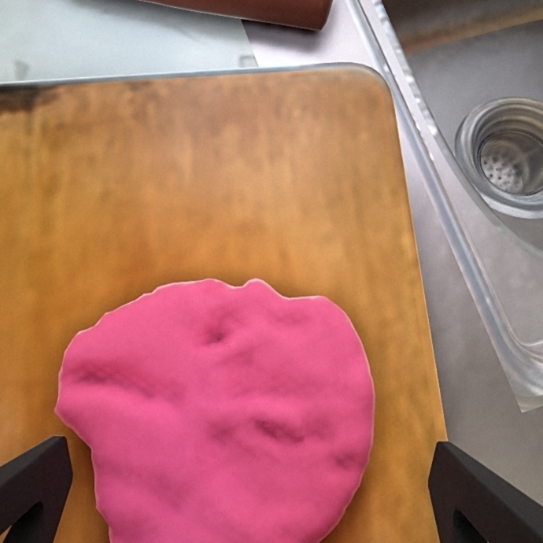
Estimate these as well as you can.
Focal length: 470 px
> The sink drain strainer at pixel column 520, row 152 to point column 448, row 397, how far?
35.9 cm
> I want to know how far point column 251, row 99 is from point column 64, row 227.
8.0 cm
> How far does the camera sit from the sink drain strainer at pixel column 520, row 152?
44.7 cm
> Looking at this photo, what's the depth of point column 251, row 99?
17.0 cm
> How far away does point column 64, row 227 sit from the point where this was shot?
15.5 cm
